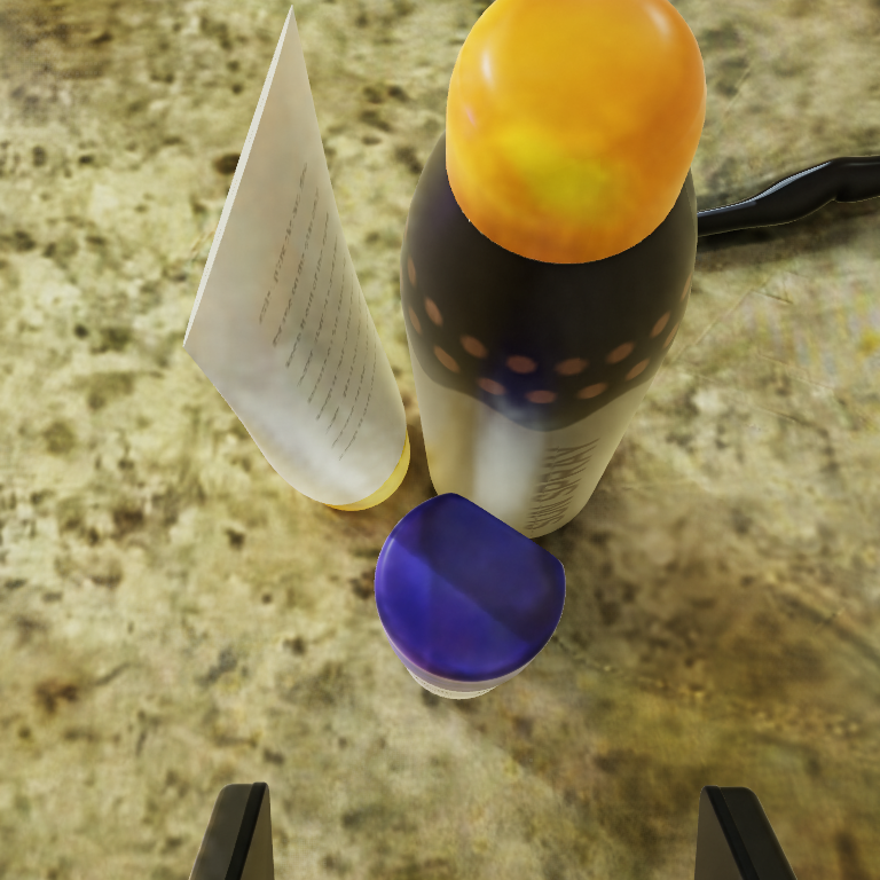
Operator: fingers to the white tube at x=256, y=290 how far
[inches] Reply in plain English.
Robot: It measures 3.5 in.
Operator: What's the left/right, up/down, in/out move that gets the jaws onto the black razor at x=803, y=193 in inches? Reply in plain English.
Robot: Go 4.3 in to the right, 3.4 in up and 7.9 in forward.
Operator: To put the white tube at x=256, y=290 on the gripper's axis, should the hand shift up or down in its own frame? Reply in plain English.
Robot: To aim directly at the white tube at x=256, y=290, the end effector must shift, in its own frame, up.
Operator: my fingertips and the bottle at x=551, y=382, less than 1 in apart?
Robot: No
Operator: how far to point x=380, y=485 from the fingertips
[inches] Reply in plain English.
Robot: Roughly 5.5 in.
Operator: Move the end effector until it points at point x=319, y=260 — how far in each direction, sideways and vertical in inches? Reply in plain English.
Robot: I'd say 1.2 in to the left and 3.0 in up.
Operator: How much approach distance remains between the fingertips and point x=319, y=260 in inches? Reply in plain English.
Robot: 2.6 in.
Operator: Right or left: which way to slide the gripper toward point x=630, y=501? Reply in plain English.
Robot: Confirmed: right.
